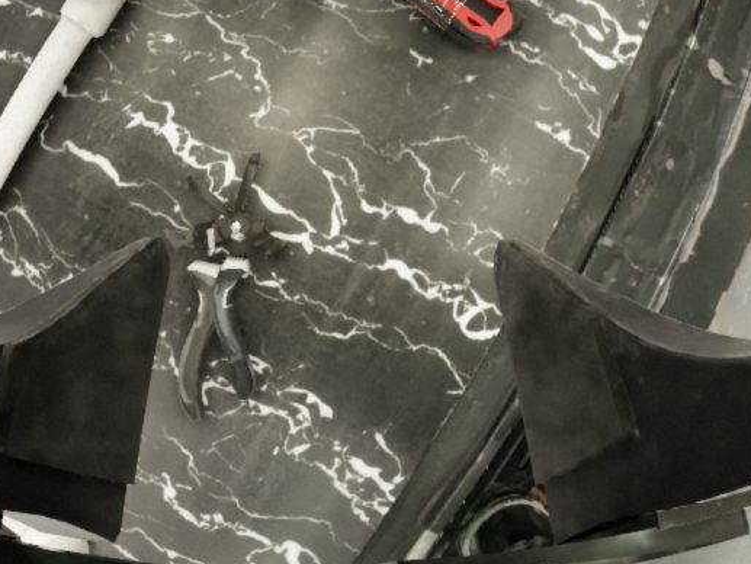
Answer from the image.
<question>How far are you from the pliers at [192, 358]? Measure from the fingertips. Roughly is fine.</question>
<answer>0.24 meters</answer>
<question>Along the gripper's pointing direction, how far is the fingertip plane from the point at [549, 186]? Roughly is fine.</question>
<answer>0.15 meters</answer>
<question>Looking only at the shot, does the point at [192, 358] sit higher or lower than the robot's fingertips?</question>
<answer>lower</answer>
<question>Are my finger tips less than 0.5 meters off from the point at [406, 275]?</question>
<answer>yes</answer>
